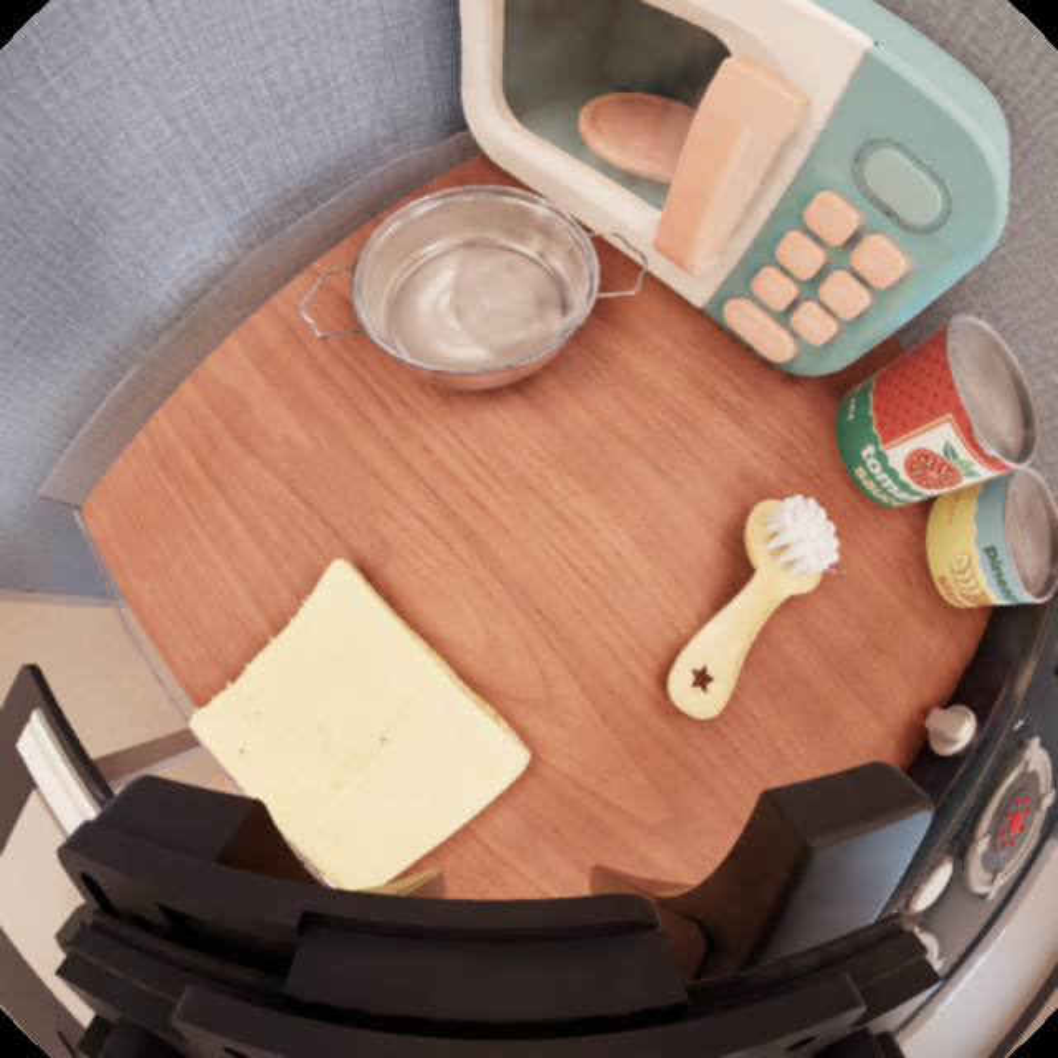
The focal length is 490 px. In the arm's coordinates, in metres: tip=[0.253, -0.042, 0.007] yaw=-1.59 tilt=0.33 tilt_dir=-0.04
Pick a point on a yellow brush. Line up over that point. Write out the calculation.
Yellow brush: at (774, 526)
Where the gripper would land: (515, 822)
Gap right in the image ~ 0.100 m
Gap up in the image ~ 0.114 m
Image right, in the arm's axes = (cos(yaw), sin(yaw)) = (cos(-1.59), sin(-1.59)) = (-0.019, -1.000)
Image up, in the arm's axes = (-sin(yaw), cos(yaw)) = (1.000, -0.019)
Move = gap right * image right + gap up * image up = 0.100 * (-0.019, -1.000) + 0.114 * (1.000, -0.019) = (0.112, -0.102) m
Target = tip + move = (0.253, -0.042) + (0.112, -0.102) = (0.365, -0.144) m
Length of the move = sqrt(0.112**2 + (-0.102)**2) = 0.151 m
Lined up before moving (within 0.02 m)? 0.151 >= 0.02, so no
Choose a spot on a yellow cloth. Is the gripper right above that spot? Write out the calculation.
Yellow cloth: at (404, 721)
Where the gripper would land: (515, 822)
Gap right in the image ~ -0.040 m
Gap up in the image ~ 0.045 m
Image right, in the arm's axes = (cos(yaw), sin(yaw)) = (cos(-1.59), sin(-1.59)) = (-0.019, -1.000)
Image up, in the arm's axes = (-sin(yaw), cos(yaw)) = (1.000, -0.019)
Move = gap right * image right + gap up * image up = -0.040 * (-0.019, -1.000) + 0.045 * (1.000, -0.019) = (0.046, 0.039) m
Target = tip + move = (0.253, -0.042) + (0.046, 0.039) = (0.299, -0.003) m
Length of the move = sqrt(0.046**2 + 0.039**2) = 0.060 m
Lined up (within 0.02 m)? 0.060 >= 0.02, so no
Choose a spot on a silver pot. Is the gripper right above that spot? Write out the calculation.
Silver pot: at (445, 305)
Where the gripper would land: (515, 822)
Gap right in the image ~ -0.028 m
Gap up in the image ~ 0.219 m
Image right, in the arm's axes = (cos(yaw), sin(yaw)) = (cos(-1.59), sin(-1.59)) = (-0.019, -1.000)
Image up, in the arm's axes = (-sin(yaw), cos(yaw)) = (1.000, -0.019)
Move = gap right * image right + gap up * image up = -0.028 * (-0.019, -1.000) + 0.219 * (1.000, -0.019) = (0.220, 0.024) m
Target = tip + move = (0.253, -0.042) + (0.220, 0.024) = (0.473, -0.018) m
Length of the move = sqrt(0.220**2 + 0.024**2) = 0.221 m
Lined up (within 0.02 m)? 0.221 >= 0.02, so no
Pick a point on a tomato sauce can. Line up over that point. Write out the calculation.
Tomato sauce can: at (921, 412)
Where the gripper would land: (515, 822)
Gap right in the image ~ 0.157 m
Gap up in the image ~ 0.152 m
Image right, in the arm's axes = (cos(yaw), sin(yaw)) = (cos(-1.59), sin(-1.59)) = (-0.019, -1.000)
Image up, in the arm's axes = (-sin(yaw), cos(yaw)) = (1.000, -0.019)
Move = gap right * image right + gap up * image up = 0.157 * (-0.019, -1.000) + 0.152 * (1.000, -0.019) = (0.149, -0.160) m
Target = tip + move = (0.253, -0.042) + (0.149, -0.160) = (0.402, -0.202) m
Length of the move = sqrt(0.149**2 + (-0.160)**2) = 0.219 m
Lined up before moving (within 0.02 m)? 0.219 >= 0.02, so no
